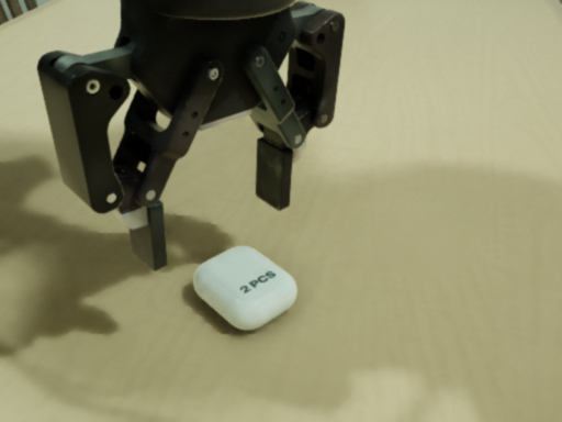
Of the surface at 447,190 and the surface at 29,334, which is a longer way from the camera? the surface at 447,190
Is the separation between the white earbud case at 223,282 and the camera under 60 cm? Answer yes or no. yes
How far does the surface at 419,169 sit from the surface at 29,334? Give it in cm. A rough figure will do. 30 cm
Looking at this photo, is the surface at 178,391 or the surface at 419,169 farther from where the picture was taken? the surface at 419,169
